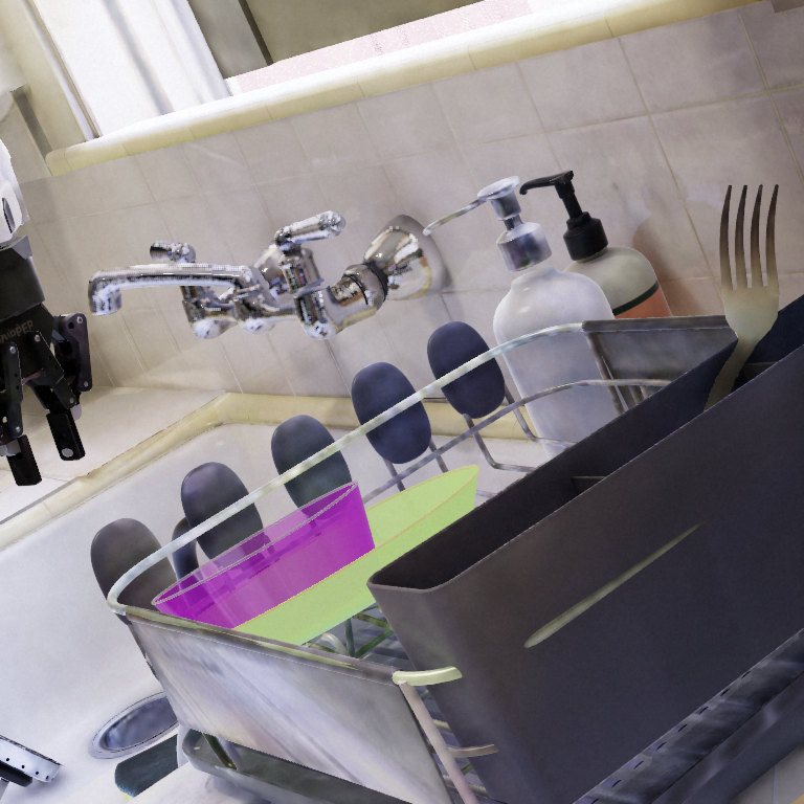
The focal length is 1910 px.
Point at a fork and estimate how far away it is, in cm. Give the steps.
Pixel: (762, 305)
Endpoints: (722, 296), (778, 301)
Size in pixels = √((778 - 722)² + (301 - 296)²) = 56 px
Actual size ≈ 2.4 cm
Distance from the camera = focal length × actual size / size in pixels = 1910 × 2.4 / 56 = 81.9 cm
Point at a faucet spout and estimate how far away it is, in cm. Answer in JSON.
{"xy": [98, 295], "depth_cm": 155.3}
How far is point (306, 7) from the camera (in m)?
0.784
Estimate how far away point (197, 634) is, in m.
0.866
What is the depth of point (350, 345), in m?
1.620
